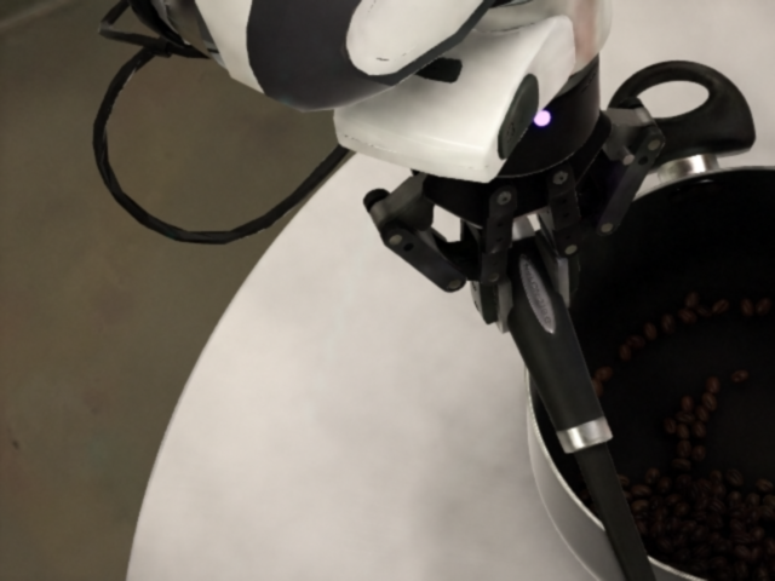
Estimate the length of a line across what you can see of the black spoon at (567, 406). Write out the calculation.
Physical size ≈ 2.3 cm
Edge pixels: (548, 413), (596, 396)
Apparent size = √((596 − 548)² + (413 − 396)²) = 51 px
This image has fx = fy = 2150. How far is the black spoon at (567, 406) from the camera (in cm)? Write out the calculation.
Distance = focal length × physical size ÷ apparent size = 2150 × 2.3 ÷ 51 = 97.0 cm
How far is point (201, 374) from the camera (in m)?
1.23
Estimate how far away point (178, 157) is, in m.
2.19
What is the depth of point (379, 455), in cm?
119.3
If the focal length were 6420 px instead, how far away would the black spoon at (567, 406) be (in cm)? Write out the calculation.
Distance = focal length × physical size ÷ apparent size = 6420 × 2.3 ÷ 51 = 289.5 cm
